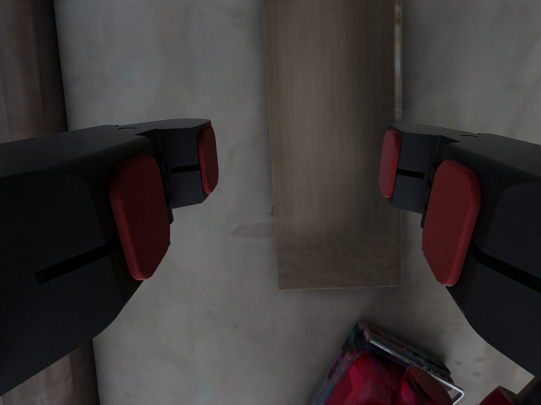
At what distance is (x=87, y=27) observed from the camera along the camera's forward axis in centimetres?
23.1

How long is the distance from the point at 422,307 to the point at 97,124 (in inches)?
12.50

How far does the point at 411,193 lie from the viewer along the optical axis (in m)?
0.123

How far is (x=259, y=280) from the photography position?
238 mm

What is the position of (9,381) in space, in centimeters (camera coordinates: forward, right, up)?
(5.9, -5.0, -3.5)

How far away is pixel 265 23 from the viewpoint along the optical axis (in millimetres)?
186

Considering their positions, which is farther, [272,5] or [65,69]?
[65,69]

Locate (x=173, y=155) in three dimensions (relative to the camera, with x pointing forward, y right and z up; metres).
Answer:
(0.129, -0.043, 0.021)

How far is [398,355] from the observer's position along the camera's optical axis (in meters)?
0.200

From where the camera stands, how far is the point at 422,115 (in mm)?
201

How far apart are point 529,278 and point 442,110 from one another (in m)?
0.192

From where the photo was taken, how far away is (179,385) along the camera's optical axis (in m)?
0.262

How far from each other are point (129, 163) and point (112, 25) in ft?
0.718

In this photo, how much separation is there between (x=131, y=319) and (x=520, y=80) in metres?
0.385

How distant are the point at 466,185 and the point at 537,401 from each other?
0.129m

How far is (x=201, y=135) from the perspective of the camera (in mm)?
135

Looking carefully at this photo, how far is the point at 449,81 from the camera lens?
19.5 centimetres

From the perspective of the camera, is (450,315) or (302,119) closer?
(302,119)

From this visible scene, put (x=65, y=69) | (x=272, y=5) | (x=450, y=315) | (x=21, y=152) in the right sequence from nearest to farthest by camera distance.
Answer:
1. (x=21, y=152)
2. (x=272, y=5)
3. (x=450, y=315)
4. (x=65, y=69)

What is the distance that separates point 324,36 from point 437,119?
0.357 feet

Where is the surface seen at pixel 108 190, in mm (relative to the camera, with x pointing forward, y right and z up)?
(68, -37, 3)

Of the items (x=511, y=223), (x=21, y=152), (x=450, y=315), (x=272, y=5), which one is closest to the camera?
(x=511, y=223)

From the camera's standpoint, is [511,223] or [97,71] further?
[97,71]
